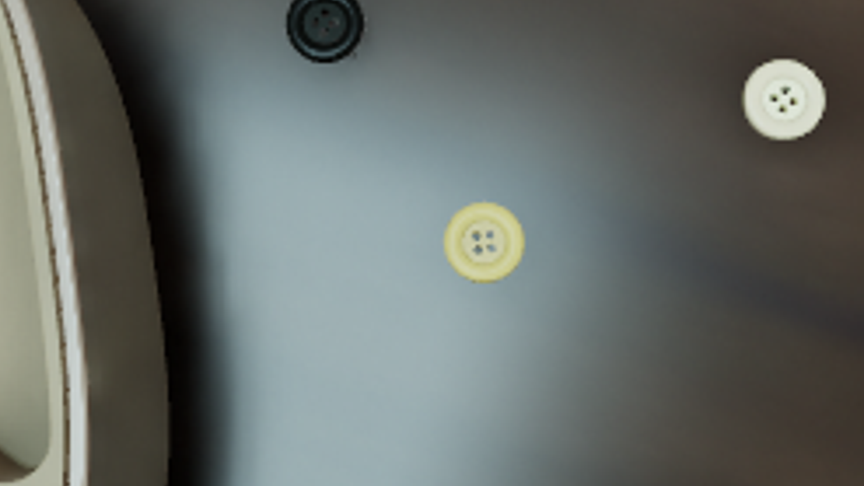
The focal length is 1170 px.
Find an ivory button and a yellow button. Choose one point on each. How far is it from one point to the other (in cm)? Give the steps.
Ivory button: at (795, 75), depth: about 16.2 cm
Yellow button: at (515, 239), depth: about 16.0 cm
Difference across the image: about 4.5 cm
Depth difference = 16.2 - 16.0 = 0.2 cm
Distance = sqrt(difference across the image^2 + depth difference^2) = sqrt(4.5^2 + 0.2^2) = 4.5 cm
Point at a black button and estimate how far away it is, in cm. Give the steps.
Position in the image: (330, 1)
Edges: (287, 24), (363, 24)
Apparent size = 363 - 287 = 76 px
Actual size: about 1.1 cm
Depth = focal length * actual size / apparent size = 1170 * 1.1 / 76 = 16.9 cm
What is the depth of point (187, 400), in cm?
16.2
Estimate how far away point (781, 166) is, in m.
0.164
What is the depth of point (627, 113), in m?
0.165
